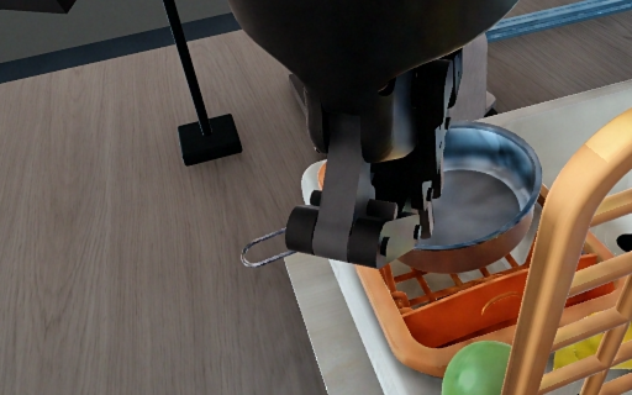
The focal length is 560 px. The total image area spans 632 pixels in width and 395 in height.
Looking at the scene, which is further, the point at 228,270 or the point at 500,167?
the point at 228,270

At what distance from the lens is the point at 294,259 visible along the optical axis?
0.443m

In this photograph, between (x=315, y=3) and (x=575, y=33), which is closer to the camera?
(x=315, y=3)

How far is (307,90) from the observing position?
12.8 cm

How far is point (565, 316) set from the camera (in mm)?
246

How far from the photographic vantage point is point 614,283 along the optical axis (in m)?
0.263

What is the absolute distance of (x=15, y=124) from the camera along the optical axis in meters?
0.657

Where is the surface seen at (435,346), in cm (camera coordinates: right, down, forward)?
(6.0, 7.4, 27.7)

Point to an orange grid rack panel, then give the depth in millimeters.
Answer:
[589, 204], 90 millimeters

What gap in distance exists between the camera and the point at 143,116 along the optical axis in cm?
63.8

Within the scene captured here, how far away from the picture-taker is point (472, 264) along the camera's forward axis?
0.928 feet

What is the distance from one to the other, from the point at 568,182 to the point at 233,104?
57.2 cm

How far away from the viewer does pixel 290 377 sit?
14.60 inches

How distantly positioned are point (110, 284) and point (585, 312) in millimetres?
352

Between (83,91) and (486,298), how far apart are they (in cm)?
59.7

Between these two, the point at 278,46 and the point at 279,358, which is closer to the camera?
the point at 278,46

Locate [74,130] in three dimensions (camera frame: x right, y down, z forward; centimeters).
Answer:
(-27.5, -7.7, 63.2)

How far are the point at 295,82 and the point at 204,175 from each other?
6.32 inches
